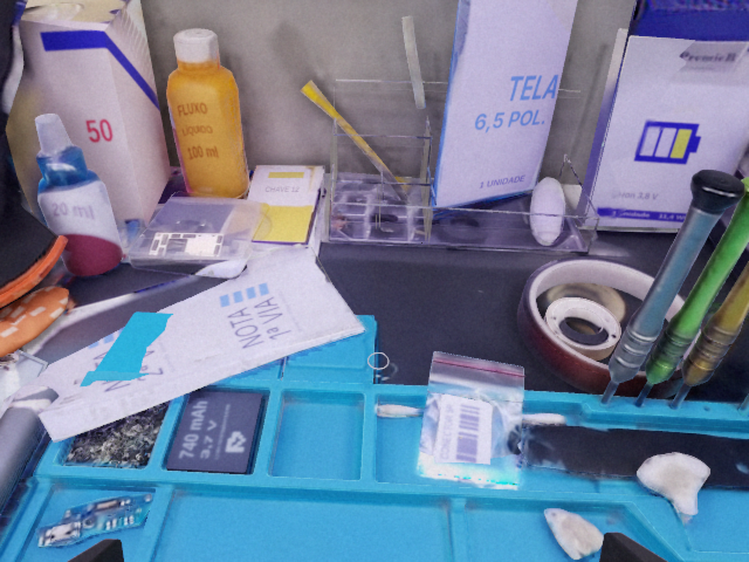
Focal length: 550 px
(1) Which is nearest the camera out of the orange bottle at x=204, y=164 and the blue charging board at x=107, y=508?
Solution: blue charging board
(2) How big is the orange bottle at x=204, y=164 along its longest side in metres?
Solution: 0.099
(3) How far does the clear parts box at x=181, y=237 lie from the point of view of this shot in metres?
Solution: 0.324
